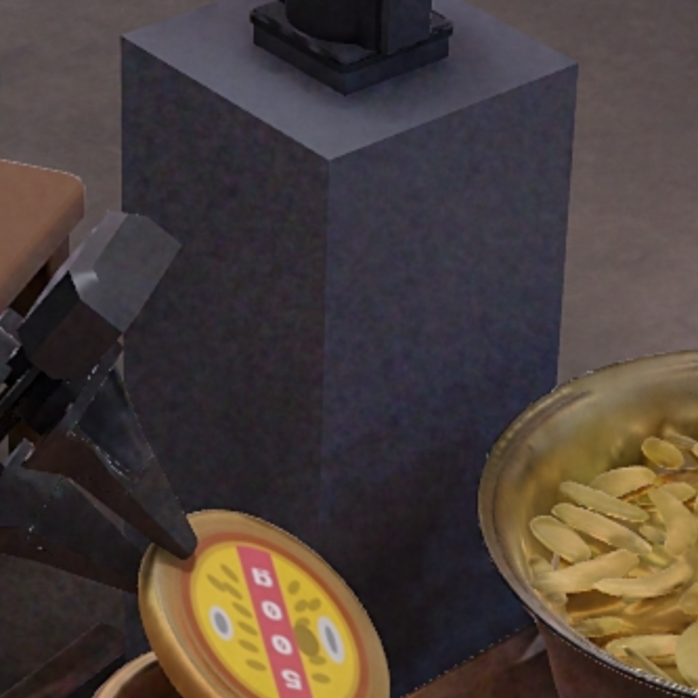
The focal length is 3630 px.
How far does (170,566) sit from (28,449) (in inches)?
2.99

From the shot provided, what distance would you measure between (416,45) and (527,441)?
176 mm

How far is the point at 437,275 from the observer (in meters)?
1.556

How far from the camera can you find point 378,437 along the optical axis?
1.577 metres

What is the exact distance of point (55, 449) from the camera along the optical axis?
4.121 ft

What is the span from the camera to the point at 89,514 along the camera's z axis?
4.308 feet

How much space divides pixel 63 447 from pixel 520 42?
39.6 cm

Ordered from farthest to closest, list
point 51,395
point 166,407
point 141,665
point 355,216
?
point 166,407, point 355,216, point 141,665, point 51,395

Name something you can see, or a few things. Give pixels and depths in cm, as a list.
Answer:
- tan jar lid (307, 644): 130.9 cm

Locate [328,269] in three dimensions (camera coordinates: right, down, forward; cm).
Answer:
(-0.9, -3.3, 150.8)

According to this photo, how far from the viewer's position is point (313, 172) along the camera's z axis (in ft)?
4.892

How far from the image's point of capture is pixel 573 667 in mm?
1481

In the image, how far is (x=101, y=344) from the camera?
48.15 inches

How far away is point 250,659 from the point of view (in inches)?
50.54

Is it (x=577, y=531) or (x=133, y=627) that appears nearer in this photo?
(x=577, y=531)

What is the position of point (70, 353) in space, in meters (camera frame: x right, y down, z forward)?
(-0.094, 0.001, 1.228)

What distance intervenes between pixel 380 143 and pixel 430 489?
0.630 feet
